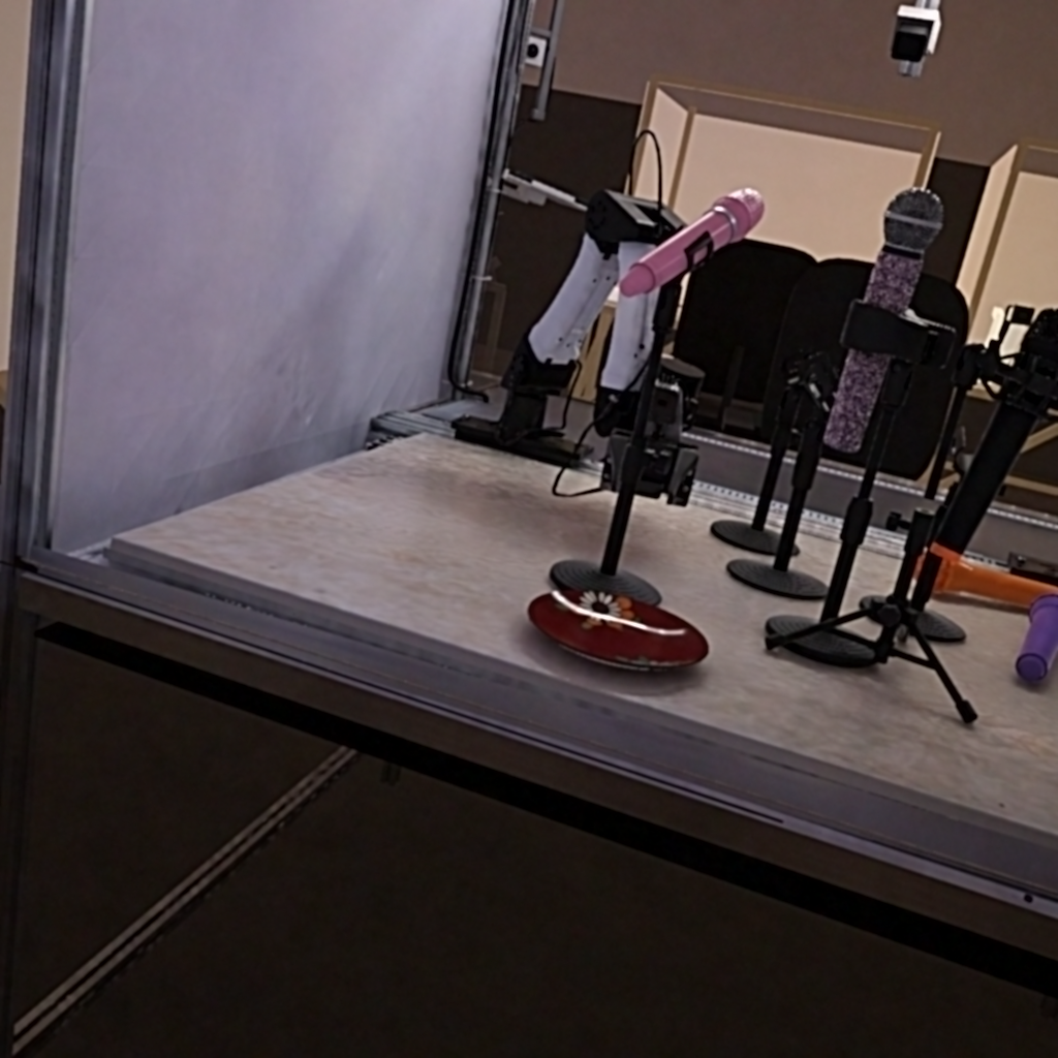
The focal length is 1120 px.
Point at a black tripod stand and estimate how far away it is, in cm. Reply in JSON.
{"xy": [881, 648], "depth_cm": 104.2}
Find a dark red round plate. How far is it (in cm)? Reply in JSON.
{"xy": [593, 630], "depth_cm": 99.4}
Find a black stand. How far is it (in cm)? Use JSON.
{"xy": [740, 530], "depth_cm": 140.0}
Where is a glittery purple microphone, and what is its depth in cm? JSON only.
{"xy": [894, 281], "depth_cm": 100.1}
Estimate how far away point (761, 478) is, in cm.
178.9
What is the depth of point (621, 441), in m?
1.26
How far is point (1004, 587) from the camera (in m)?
1.34
